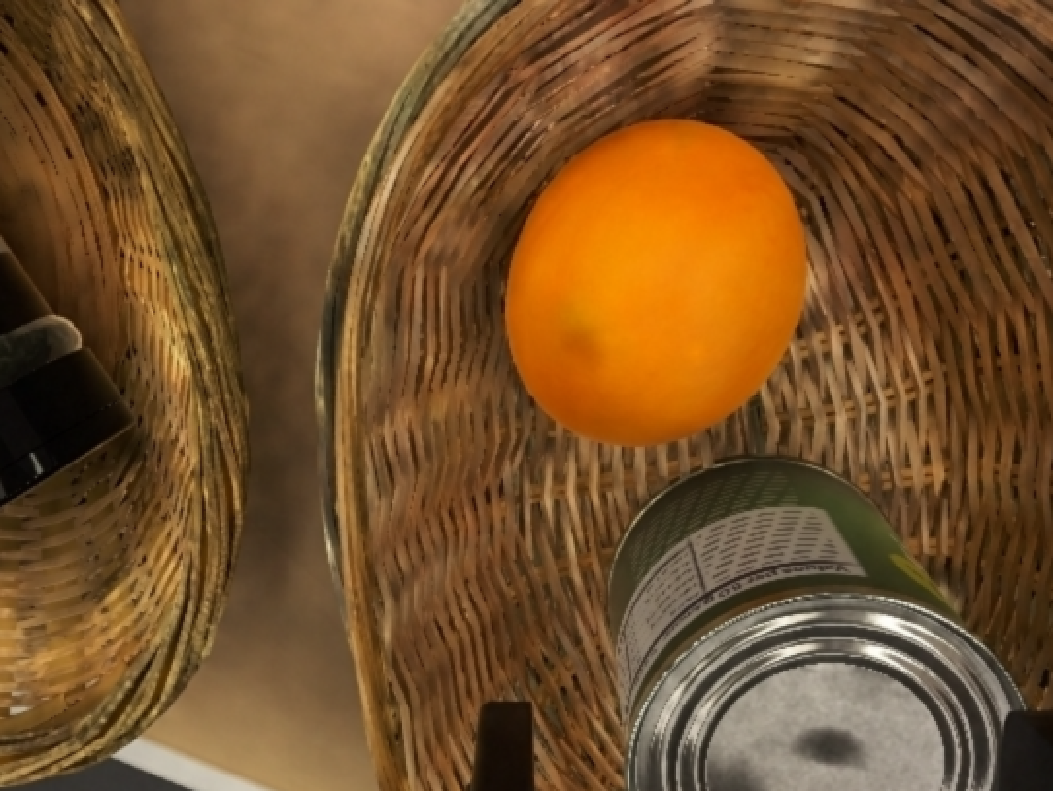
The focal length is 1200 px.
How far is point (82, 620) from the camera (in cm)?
27.2
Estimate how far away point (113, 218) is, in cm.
27.4
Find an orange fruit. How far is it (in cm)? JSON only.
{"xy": [657, 261], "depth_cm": 19.7}
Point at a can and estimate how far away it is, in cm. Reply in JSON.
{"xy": [762, 683], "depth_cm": 19.8}
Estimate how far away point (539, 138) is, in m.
0.22
